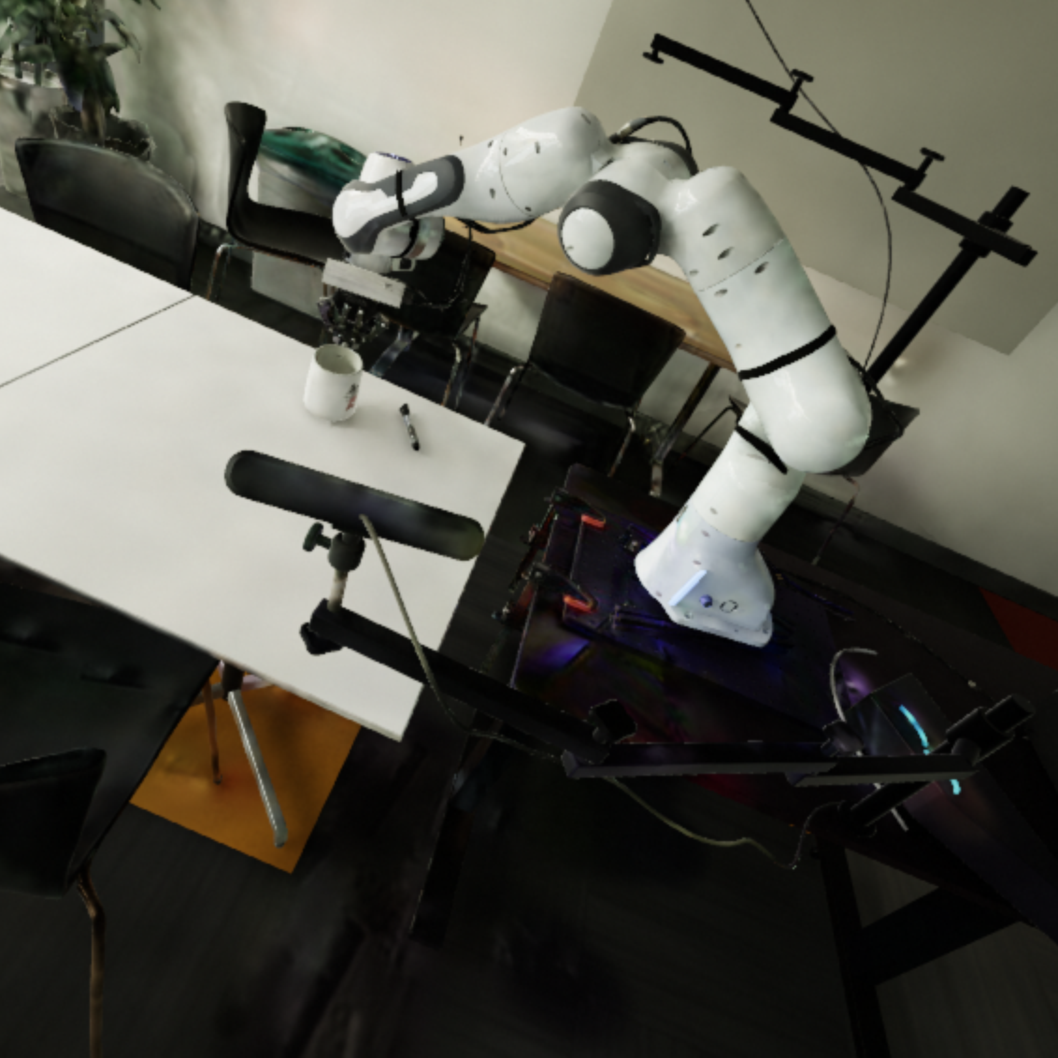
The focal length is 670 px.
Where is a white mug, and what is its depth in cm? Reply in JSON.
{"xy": [328, 395], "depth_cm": 117.0}
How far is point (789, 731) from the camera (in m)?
0.927
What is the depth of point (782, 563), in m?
1.263
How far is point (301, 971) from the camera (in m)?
1.198
